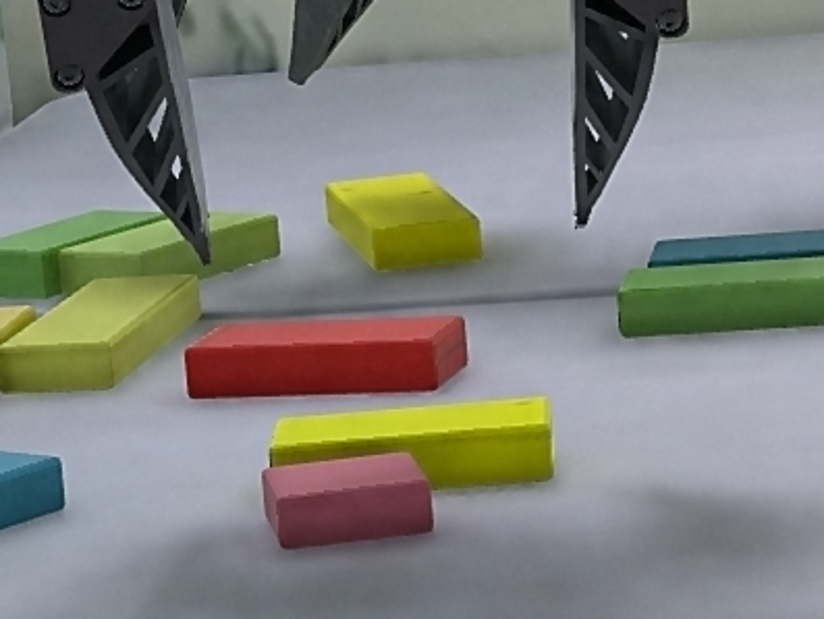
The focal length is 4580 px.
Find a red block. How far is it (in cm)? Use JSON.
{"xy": [210, 366], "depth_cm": 108.9}
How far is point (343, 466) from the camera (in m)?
0.95
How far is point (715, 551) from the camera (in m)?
0.90
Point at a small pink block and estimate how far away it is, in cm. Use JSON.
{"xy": [320, 495], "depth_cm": 93.0}
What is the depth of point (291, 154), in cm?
147.9
